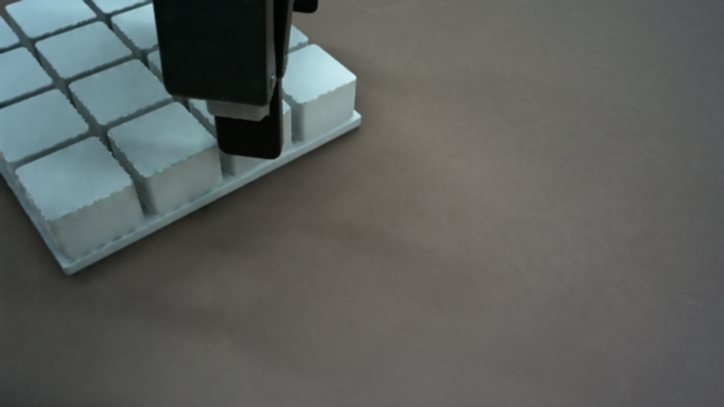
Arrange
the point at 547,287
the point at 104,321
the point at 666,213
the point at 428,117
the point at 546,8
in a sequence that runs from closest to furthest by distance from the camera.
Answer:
the point at 104,321 < the point at 547,287 < the point at 666,213 < the point at 428,117 < the point at 546,8

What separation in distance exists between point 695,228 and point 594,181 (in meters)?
0.04

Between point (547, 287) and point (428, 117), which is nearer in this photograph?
point (547, 287)

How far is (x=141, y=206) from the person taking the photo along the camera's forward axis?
0.738 feet

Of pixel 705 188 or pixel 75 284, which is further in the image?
pixel 705 188

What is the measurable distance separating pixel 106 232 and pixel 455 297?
4.72 inches

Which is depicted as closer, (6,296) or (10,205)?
(6,296)

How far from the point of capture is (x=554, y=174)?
0.848 feet

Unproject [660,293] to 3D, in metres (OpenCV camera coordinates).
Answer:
(0.105, 0.032, 0.222)

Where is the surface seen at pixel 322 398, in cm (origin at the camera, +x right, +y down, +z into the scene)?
(-1.2, 5.8, 18.8)

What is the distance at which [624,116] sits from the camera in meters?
0.29

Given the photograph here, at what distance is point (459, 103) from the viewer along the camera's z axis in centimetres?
28.5

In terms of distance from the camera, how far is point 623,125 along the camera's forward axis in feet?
0.93

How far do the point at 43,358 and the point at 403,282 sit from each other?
11.6cm

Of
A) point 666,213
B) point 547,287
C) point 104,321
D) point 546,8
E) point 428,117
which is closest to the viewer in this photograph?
point 104,321

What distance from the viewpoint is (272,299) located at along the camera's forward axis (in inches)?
8.26

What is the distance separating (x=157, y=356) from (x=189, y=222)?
0.175 ft

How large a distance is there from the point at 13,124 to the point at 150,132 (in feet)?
0.15

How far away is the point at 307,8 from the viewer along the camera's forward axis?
278 mm

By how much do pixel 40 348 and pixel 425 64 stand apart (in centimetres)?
20.2

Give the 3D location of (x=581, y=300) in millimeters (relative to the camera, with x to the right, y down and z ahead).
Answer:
(76, 33, 218)

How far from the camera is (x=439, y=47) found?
0.31 m

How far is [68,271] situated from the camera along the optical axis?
208mm
